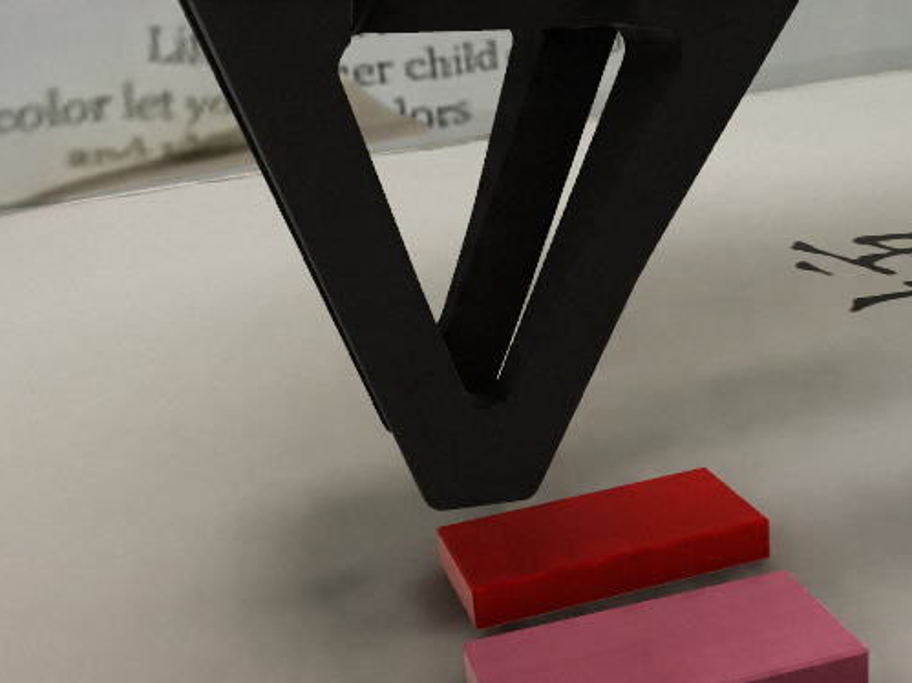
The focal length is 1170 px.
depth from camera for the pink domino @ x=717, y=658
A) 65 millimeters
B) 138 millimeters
B
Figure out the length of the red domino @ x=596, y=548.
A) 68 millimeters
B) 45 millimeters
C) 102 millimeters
B
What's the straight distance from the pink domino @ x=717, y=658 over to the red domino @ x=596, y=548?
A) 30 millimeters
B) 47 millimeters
A
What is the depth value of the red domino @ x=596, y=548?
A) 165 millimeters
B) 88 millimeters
A
